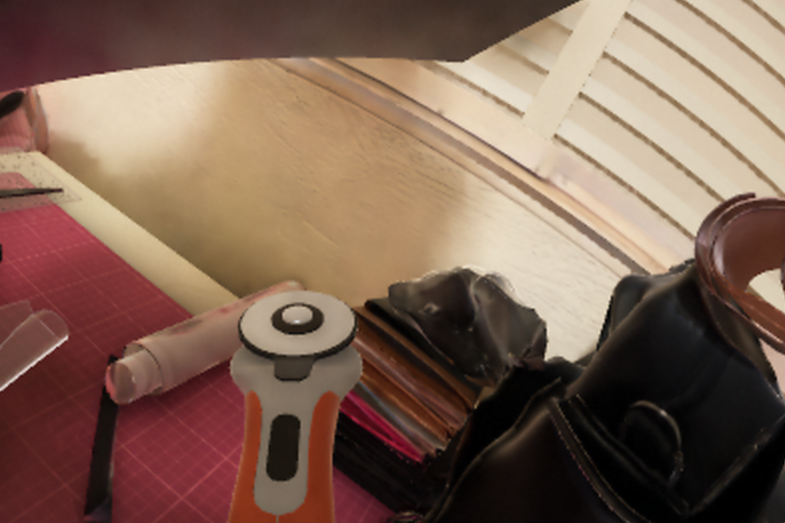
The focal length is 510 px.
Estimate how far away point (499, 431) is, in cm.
31.2
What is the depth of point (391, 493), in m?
0.357
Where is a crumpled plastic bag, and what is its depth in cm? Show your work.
Pixel: (499, 323)
Edges: (428, 274), (532, 368)
Size in pixels = sqrt((532 - 428)**2 + (368 - 274)**2) = 140 px
Physical size ~ 9.0 cm
Depth = focal length * physical size / size in pixels = 510 * 9.0 / 140 = 32.8 cm
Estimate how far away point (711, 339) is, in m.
0.181
